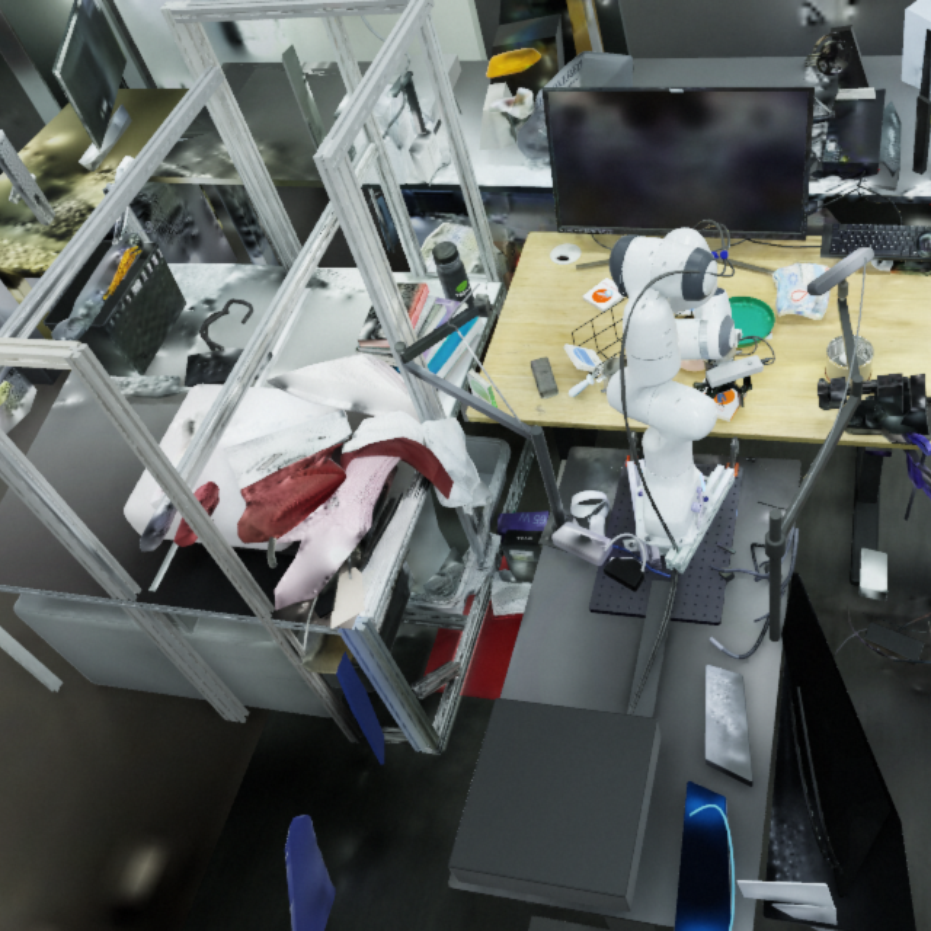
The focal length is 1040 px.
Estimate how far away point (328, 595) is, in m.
2.530
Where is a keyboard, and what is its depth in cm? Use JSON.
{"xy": [840, 240], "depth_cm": 289.6}
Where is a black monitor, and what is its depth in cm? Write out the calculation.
Pixel: (696, 133)
Endpoints: (549, 164), (810, 164)
Span in the image = 810 - 549 = 261 px
Physical span ≈ 72.4 cm
Distance from the camera = focal length * physical span / span in the image = 1040 * 72.4 / 261 = 288.5 cm
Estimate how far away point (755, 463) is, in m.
2.604
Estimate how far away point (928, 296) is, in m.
2.813
